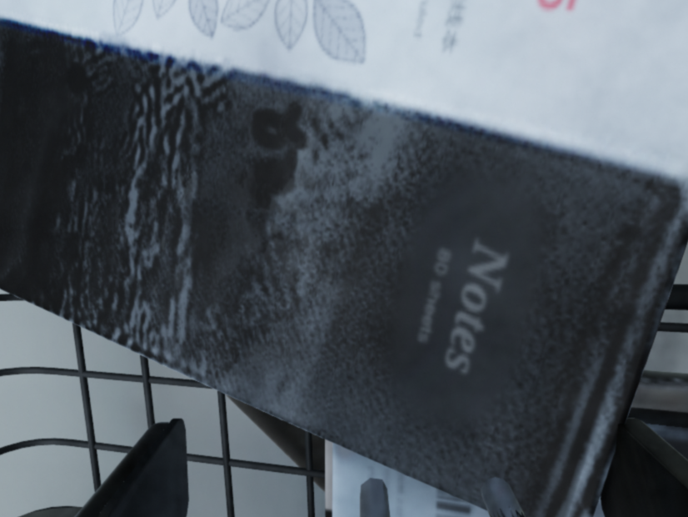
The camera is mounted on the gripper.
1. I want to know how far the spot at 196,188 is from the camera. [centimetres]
~14.2 centimetres.
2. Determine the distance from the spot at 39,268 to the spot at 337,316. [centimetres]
~10.1 centimetres.
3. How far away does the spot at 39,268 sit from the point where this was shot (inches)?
~6.8 inches.
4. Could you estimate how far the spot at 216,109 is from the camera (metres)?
~0.137 metres.
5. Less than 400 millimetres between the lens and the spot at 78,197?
Yes.
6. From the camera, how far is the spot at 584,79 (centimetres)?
~10.2 centimetres.
